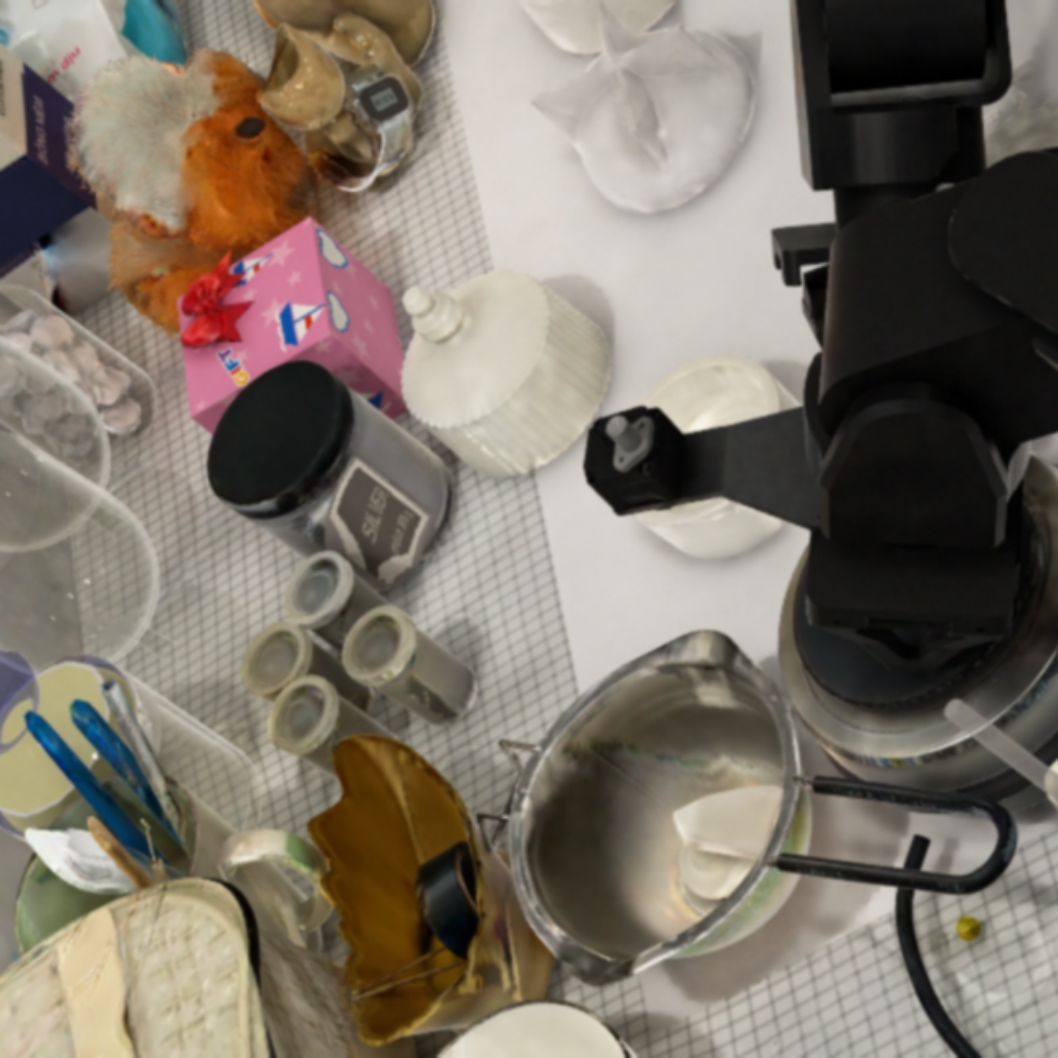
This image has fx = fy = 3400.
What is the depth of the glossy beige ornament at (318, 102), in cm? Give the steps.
Physical size ≈ 3.3 cm
Edge pixels: (293, 128), (343, 78)
Size in the image = sqrt((343 - 293)^2 + (128 - 78)^2) = 71 px
Depth = focal length * physical size / size in the image = 3400 * 3.3 / 71 = 158.0 cm
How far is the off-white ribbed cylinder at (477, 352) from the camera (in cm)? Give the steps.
Physical size ≈ 9.7 cm
Edge pixels: (403, 296), (581, 432)
Size in the image = sqrt((581 - 403)^2 + (432 - 296)^2) = 224 px
Depth = focal length * physical size / size in the image = 3400 * 9.7 / 224 = 147.2 cm
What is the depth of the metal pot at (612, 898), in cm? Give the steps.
Physical size ≈ 11.2 cm
Edge pixels: (697, 630), (771, 917)
Size in the image = sqrt((771 - 697)^2 + (917 - 630)^2) = 296 px
Depth = focal length * physical size / size in the image = 3400 * 11.2 / 296 = 128.6 cm
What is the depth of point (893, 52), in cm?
122.3
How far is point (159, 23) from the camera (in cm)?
171.7
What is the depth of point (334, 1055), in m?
1.28
